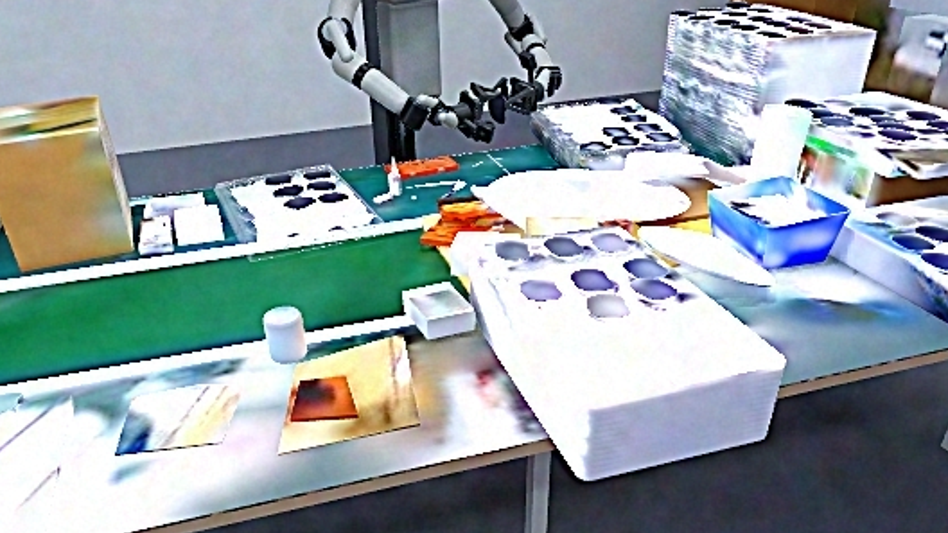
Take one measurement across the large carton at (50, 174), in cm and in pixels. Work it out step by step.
True span ≈ 38.6 cm
Edges: (30, 104), (75, 261)
Apparent span = √((75 − 30)² + (261 − 104)²) = 163 px
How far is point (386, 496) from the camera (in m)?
2.099
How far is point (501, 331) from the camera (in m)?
1.224
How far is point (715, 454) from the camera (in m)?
2.195
